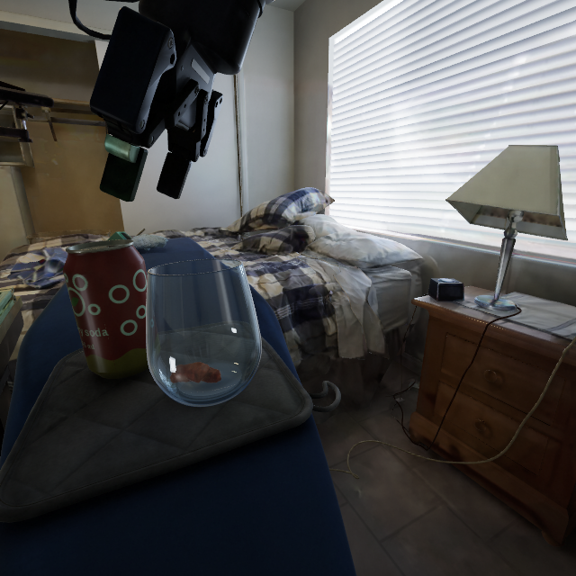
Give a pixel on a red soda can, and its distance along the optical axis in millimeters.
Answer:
(103, 303), 272 millimeters

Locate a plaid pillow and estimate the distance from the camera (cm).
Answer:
[293, 222], 223.0 cm

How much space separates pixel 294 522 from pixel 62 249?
189.1 cm

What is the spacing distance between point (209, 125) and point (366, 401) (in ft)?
5.34

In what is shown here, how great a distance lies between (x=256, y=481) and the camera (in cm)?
20.2

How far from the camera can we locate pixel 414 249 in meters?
1.89

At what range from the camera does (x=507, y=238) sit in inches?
44.13

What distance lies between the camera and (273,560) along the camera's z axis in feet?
0.52

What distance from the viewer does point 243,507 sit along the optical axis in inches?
7.32

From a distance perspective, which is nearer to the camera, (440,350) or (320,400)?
(440,350)

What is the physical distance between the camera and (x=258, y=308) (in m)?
0.49

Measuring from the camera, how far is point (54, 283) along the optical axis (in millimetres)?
1221

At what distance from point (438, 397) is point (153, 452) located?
4.404 ft

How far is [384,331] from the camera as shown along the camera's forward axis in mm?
1648

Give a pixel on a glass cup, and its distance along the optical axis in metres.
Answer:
(199, 305), 0.222 metres

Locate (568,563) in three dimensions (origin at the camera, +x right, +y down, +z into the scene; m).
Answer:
(0.840, 0.827, 0.985)

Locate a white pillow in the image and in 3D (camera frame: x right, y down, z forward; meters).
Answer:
(362, 253), at (0.348, -0.162, 1.541)

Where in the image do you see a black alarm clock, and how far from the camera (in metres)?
(436,292), 1.258 metres

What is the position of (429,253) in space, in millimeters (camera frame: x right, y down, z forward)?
(778, -190, 1803)

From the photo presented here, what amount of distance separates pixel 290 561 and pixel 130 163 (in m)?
0.25

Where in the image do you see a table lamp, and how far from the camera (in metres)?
(493, 197), 0.993 metres

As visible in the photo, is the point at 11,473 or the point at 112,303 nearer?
the point at 11,473
